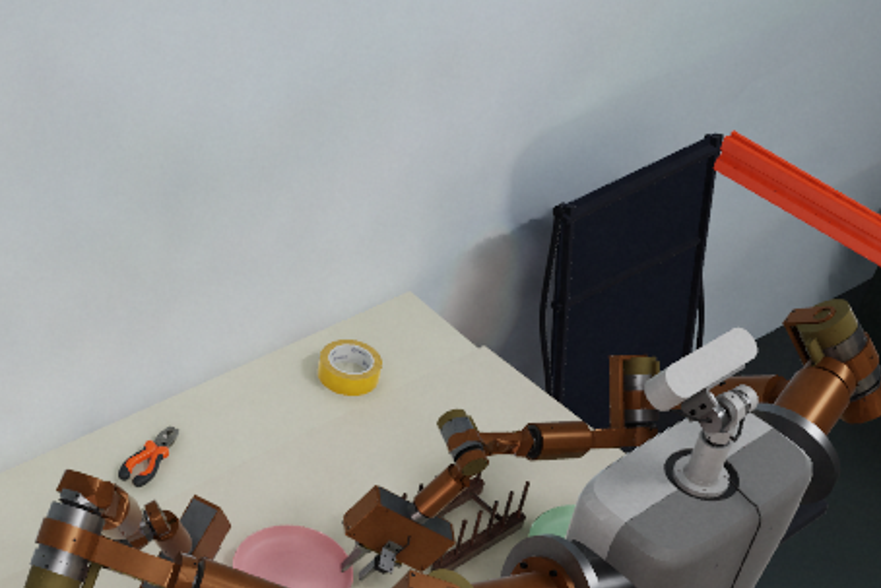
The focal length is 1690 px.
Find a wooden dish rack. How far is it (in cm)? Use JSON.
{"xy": [501, 526], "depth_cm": 281.9}
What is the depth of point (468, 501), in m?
2.885
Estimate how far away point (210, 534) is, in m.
2.355
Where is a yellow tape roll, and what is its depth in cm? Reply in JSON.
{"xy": [332, 381], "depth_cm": 303.8}
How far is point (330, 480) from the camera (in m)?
2.892
